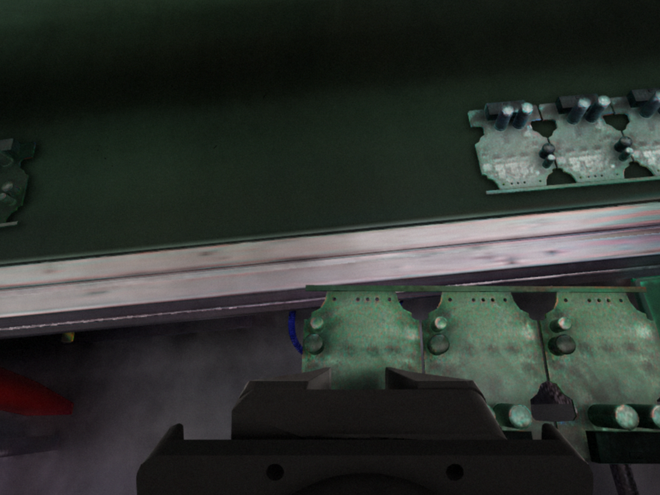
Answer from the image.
Operator: depth of the spot at pixel (648, 220)
Give it in mm.
Robot: 303 millimetres.
Operator: Straight-line distance, the spot at pixel (521, 29) to the circuit board at (602, 374) (mm)?
Robot: 329 millimetres.
Operator: Is the spot at pixel (129, 54) more in the foreground than the circuit board at (602, 374)? (Y/N)
Robot: N.
Operator: How far does the spot at pixel (634, 115) lie from the point of view of this shot (mm)?
Robot: 333 millimetres.
